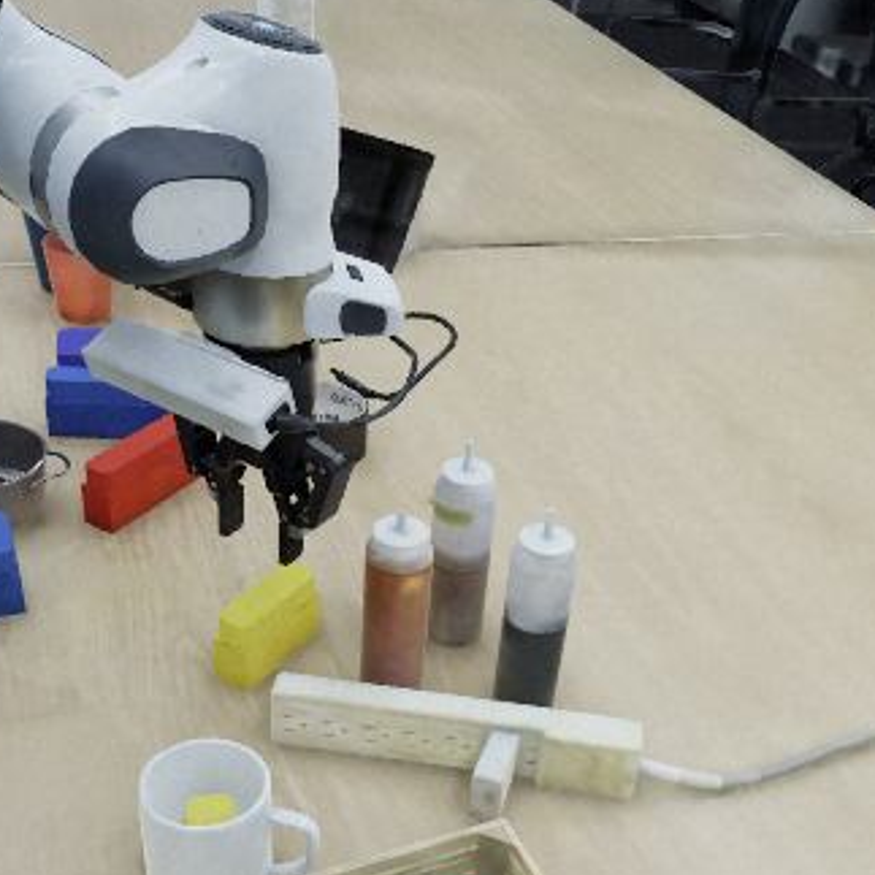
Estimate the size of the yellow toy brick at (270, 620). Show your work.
Physical span ≈ 10.0 cm
Opposite edges: (214, 669), (314, 583)
Span in the image = √((314 - 214)² + (669 - 583)²) = 132 px
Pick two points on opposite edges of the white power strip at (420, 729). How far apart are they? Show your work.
Physical span ≈ 26.1 cm
Opposite edges: (270, 708), (638, 760)
Span in the image = √((638 - 270)² + (760 - 708)²) = 372 px
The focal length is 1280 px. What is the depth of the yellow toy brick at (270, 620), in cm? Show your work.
Distance from the camera = focal length × physical span / span in the image = 1280 × 10.0 / 132 = 97.0 cm
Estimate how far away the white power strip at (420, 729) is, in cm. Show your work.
Distance from the camera = focal length × physical span / span in the image = 1280 × 26.1 / 372 = 89.8 cm
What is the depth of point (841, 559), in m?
1.205
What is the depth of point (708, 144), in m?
2.212
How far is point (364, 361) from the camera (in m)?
1.419
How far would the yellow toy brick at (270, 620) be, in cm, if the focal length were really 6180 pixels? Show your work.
Distance from the camera = focal length × physical span / span in the image = 6180 × 10.0 / 132 = 468.2 cm
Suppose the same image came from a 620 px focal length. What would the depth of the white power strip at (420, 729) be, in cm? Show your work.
Distance from the camera = focal length × physical span / span in the image = 620 × 26.1 / 372 = 43.5 cm
